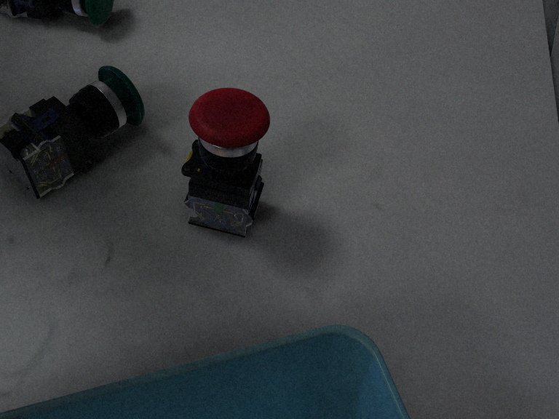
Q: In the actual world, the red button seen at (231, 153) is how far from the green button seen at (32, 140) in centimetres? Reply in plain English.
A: In the real scene, the red button seen at (231, 153) and the green button seen at (32, 140) are separated by 11 centimetres, point to point.
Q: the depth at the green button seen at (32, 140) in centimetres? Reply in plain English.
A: In camera coordinates, the green button seen at (32, 140) has a depth of 35 centimetres.
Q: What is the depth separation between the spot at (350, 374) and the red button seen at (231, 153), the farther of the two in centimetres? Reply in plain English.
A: The extra depth of the red button seen at (231, 153) over the spot at (350, 374) is 9 centimetres.
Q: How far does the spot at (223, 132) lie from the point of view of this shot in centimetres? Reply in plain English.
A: The spot at (223, 132) is at a depth of 31 centimetres.
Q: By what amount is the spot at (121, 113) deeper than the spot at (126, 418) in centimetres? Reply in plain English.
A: From the camera, the spot at (121, 113) is more distant than the spot at (126, 418) by 16 centimetres.
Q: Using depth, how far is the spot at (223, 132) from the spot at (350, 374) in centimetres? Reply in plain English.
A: In the real scene, the spot at (223, 132) and the spot at (350, 374) are separated by 13 centimetres, point to point.
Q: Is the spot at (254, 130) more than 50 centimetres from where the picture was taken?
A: No
